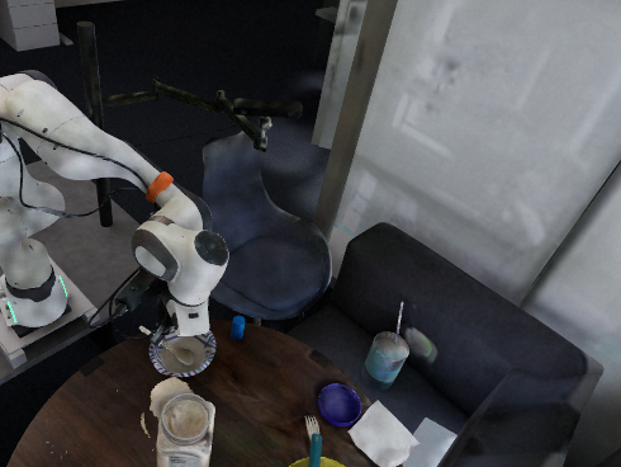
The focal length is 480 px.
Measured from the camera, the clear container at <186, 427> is 0.845 m away.
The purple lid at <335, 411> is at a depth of 1.064 m.
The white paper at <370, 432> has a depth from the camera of 1.042 m.
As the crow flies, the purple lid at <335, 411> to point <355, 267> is 1.052 m.
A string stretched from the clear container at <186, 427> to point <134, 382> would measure 0.235 m.
